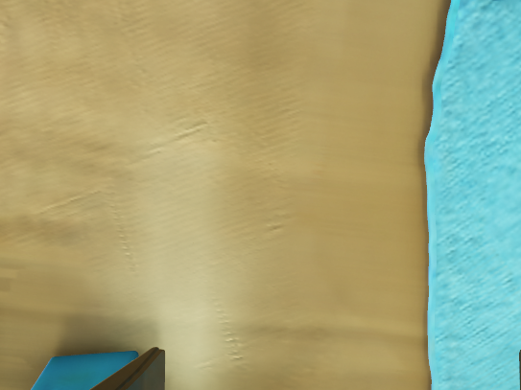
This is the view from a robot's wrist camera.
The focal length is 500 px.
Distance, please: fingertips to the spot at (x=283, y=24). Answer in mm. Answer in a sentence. Measured at the fingertips, my distance to the spot at (x=283, y=24) is 91 mm.
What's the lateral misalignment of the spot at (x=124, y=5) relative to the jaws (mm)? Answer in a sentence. For the fingers to line up with the spot at (x=124, y=5), the hand should shift 57 mm left.
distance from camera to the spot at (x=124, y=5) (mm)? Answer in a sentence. In this image, the depth of the spot at (x=124, y=5) is roughly 135 mm.
